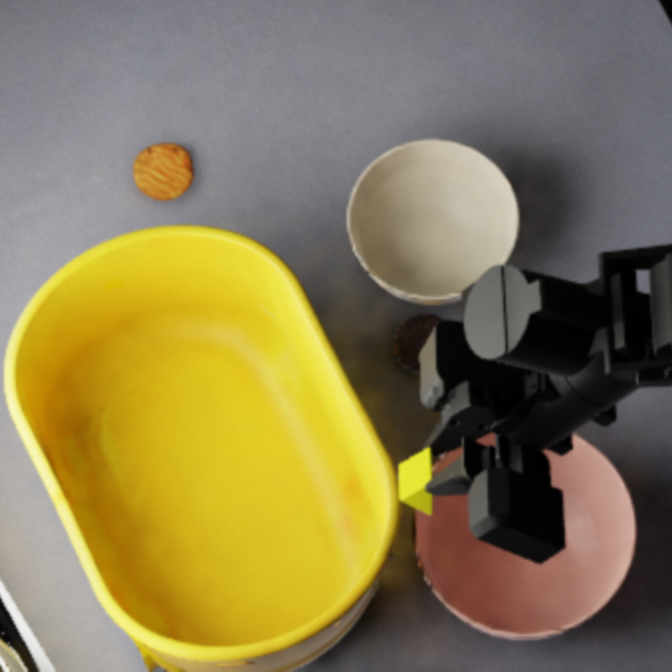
What's the 3D distance the yellow triangular block at (411,492) to the white bowl at (454,221) (meters)? Number only. Answer: 0.31
Before I do anything, I need to know how wide the golden-brown cookie at (155,177) is. In meters, please. Number only. Answer: 0.04
